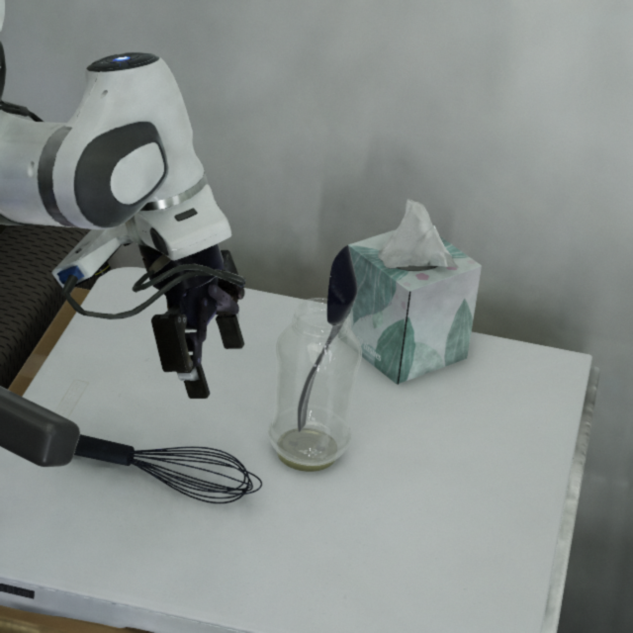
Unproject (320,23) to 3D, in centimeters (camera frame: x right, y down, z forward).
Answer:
(0.6, -36.3, 233.2)

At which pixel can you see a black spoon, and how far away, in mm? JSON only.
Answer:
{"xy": [344, 276], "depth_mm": 1889}

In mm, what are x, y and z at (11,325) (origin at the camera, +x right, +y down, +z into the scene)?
(-372, 11, 2296)

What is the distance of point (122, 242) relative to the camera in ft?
6.00

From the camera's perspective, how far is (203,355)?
2181mm

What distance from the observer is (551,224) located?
7.876 feet

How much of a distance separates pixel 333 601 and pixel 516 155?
0.75m

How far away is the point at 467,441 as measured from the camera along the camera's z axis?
208.3cm

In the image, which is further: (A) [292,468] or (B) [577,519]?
(B) [577,519]

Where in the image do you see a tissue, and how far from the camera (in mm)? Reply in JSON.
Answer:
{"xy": [416, 249], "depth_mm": 2133}

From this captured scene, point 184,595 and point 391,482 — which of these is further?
point 391,482

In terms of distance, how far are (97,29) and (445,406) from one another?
2.266ft

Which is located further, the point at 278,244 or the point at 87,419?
the point at 278,244

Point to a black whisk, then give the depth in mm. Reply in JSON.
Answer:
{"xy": [86, 448], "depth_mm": 1974}

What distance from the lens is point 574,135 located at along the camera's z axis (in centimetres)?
233.0

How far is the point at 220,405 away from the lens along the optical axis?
6.893 feet

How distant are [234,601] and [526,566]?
1.001 feet

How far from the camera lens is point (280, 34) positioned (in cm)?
235.2

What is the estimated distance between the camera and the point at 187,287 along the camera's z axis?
1.81 meters

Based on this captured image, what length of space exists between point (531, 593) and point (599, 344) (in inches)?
26.22

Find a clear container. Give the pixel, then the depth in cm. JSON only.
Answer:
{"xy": [303, 428], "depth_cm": 197.3}
